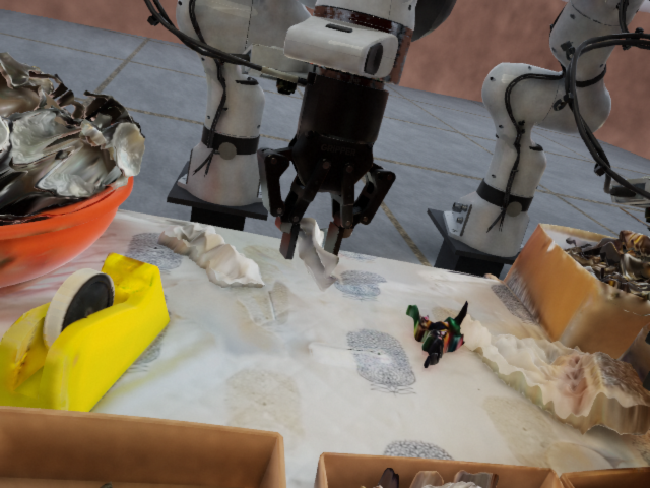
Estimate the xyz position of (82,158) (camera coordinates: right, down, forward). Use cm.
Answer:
(-30.9, -10.9, 64.4)

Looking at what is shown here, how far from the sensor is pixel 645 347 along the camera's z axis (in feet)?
2.18

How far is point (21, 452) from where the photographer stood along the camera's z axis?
0.42m

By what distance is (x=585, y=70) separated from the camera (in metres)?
0.92

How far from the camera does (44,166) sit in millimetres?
610

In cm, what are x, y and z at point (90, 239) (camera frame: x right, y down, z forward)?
(-30.7, -0.6, 66.4)

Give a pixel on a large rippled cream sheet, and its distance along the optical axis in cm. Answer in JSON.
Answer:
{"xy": [585, 383], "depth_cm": 67.4}

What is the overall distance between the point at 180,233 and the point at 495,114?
0.67 m

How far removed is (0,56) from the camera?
2.149 feet

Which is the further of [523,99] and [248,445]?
[523,99]

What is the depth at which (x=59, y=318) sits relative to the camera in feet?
1.54

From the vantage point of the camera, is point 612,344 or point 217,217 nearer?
point 612,344

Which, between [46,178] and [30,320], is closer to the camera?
[30,320]

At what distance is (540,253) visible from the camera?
92.6 cm

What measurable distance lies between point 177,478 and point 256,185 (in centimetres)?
68.2

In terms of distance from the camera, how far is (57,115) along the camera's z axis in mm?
654

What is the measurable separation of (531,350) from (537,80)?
0.54 m

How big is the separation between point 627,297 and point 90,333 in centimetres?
74.8
